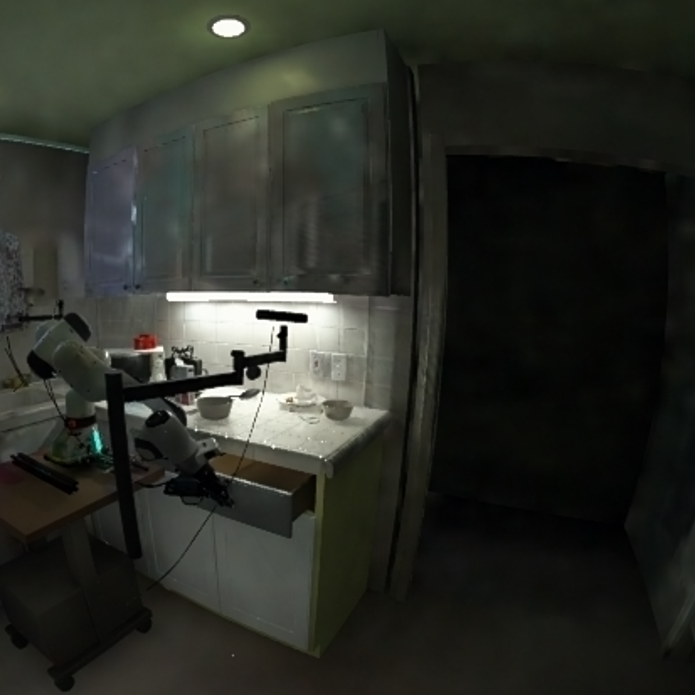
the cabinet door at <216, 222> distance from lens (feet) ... 5.4
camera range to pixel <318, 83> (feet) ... 4.6
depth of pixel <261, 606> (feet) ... 4.5
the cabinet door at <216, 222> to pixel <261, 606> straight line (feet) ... 5.0
